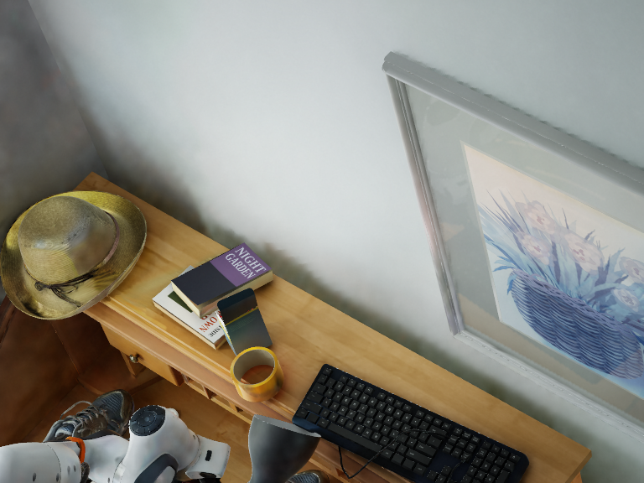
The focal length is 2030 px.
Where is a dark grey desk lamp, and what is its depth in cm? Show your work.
Position in the image: (277, 446)
Endpoints: (248, 446), (306, 462)
Size in the image = √((306 − 248)² + (462 − 446)²) = 60 px
True size ≈ 10.8 cm
Depth = focal length × true size / size in the image = 2030 × 10.8 / 60 = 365.4 cm
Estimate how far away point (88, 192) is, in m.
4.146
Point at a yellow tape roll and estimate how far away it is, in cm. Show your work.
Position in the image: (266, 355)
Endpoints: (246, 348), (267, 399)
Size in the image = √((267 − 246)² + (399 − 348)²) = 55 px
True size ≈ 10.4 cm
Depth = focal length × true size / size in the image = 2030 × 10.4 / 55 = 383.9 cm
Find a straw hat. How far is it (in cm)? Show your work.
Position in the image: (45, 247)
Endpoints: (14, 305), (122, 197)
Size in the image = √((122 − 14)² + (305 − 197)²) = 153 px
True size ≈ 30.8 cm
Depth = focal length × true size / size in the image = 2030 × 30.8 / 153 = 408.7 cm
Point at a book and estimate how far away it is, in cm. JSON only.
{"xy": [175, 304], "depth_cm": 391.2}
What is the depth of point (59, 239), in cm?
396.2
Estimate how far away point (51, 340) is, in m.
4.284
